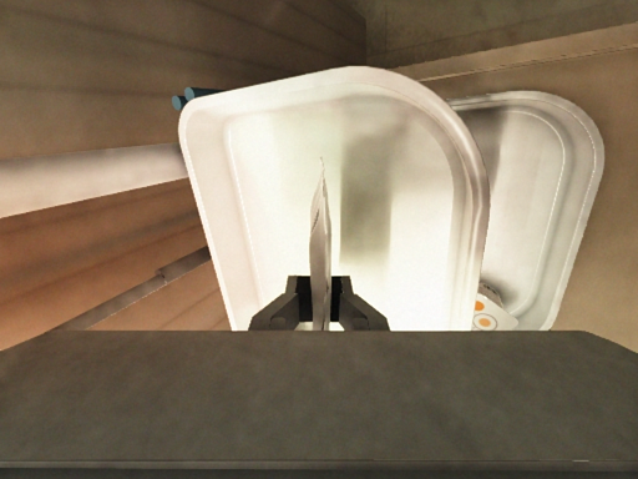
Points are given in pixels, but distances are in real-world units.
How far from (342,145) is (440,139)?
72 millimetres

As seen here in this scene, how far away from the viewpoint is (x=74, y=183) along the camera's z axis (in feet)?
0.58

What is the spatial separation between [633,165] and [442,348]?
0.38 meters

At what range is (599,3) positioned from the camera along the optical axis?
31.26 inches

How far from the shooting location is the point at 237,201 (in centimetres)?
28.3

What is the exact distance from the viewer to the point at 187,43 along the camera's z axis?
45.3cm

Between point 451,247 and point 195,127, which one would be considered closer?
point 451,247

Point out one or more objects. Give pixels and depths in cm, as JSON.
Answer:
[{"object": "white packet", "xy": [319, 230], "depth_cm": 10.0}]

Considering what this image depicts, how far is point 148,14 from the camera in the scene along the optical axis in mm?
397

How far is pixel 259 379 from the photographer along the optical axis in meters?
0.07

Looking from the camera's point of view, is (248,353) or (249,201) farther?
(249,201)

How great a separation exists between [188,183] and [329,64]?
0.67 metres

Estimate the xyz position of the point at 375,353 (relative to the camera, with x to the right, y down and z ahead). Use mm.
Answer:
(17, 34, 79)

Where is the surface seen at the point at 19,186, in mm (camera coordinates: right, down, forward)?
(-177, -31, 156)

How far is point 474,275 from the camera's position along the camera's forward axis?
15.6cm

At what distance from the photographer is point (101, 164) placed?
0.19m

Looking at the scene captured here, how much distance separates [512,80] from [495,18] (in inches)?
36.28
